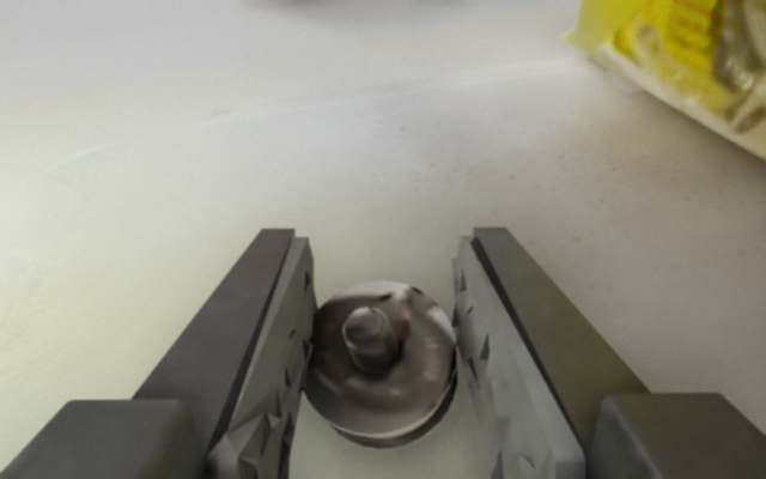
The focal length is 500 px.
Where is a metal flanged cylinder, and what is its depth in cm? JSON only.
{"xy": [374, 404], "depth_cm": 6.0}
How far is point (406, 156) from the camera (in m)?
0.138
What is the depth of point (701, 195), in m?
0.128
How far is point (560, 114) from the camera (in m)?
0.155
